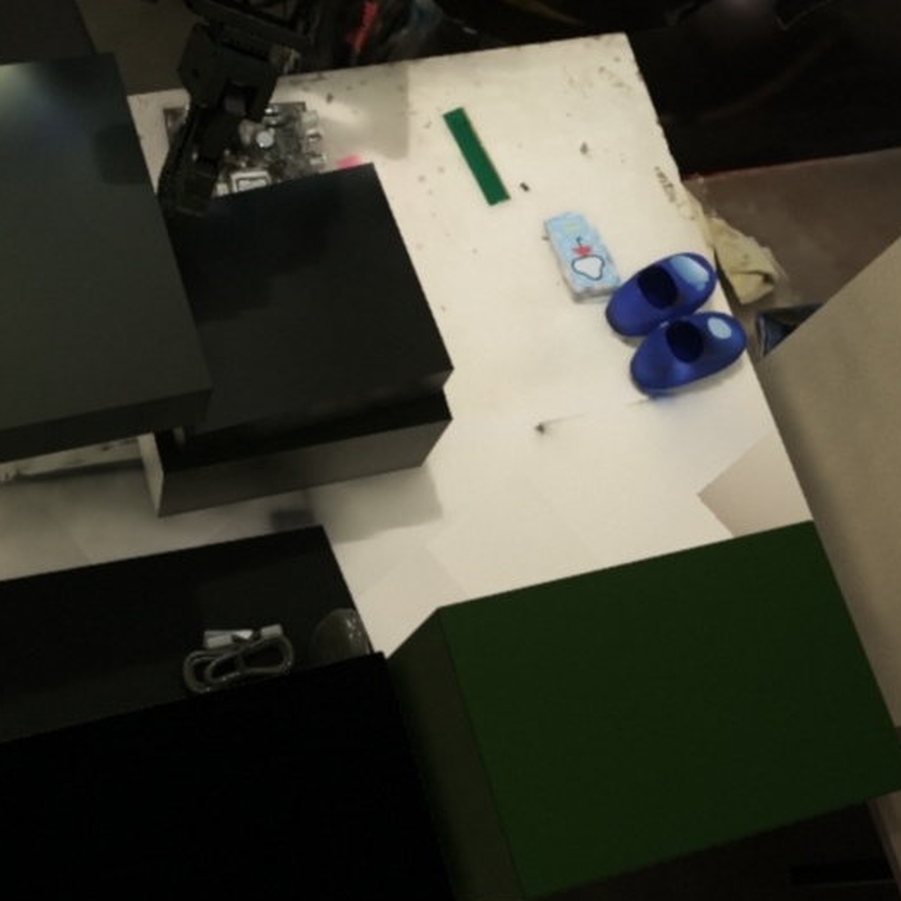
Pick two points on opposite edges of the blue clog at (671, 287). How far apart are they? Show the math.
True size ≈ 14.1 cm
Endpoints: (607, 320), (713, 267)
Size in pixels = √((713 − 607)² + (320 − 267)²) = 119 px
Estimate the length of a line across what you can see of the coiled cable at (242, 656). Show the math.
True size ≈ 11.0 cm
Endpoints: (184, 671), (291, 645)
Size in pixels = √((291 − 184)² + (671 − 645)²) = 110 px
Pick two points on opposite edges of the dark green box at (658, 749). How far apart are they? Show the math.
True size ≈ 19.8 cm
Endpoints: (604, 568), (689, 852)
Size in pixels = √((689 − 604)² + (852 − 568)²) = 296 px
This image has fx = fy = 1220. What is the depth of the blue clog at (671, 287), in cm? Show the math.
Depth = focal length × true size / size in pixels = 1220 × 14.1 / 119 = 144.6 cm
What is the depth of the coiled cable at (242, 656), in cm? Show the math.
Depth = focal length × true size / size in pixels = 1220 × 11.0 / 110 = 122.0 cm
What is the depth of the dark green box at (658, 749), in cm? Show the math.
Depth = focal length × true size / size in pixels = 1220 × 19.8 / 296 = 81.6 cm
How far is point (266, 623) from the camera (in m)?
1.24
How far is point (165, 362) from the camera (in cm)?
99.0
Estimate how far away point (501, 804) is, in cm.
79.7
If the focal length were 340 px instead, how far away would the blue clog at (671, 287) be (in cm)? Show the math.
Depth = focal length × true size / size in pixels = 340 × 14.1 / 119 = 40.3 cm
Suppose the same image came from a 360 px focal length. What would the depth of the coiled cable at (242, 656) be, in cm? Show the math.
Depth = focal length × true size / size in pixels = 360 × 11.0 / 110 = 36.0 cm
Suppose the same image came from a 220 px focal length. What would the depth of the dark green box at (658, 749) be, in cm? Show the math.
Depth = focal length × true size / size in pixels = 220 × 19.8 / 296 = 14.7 cm
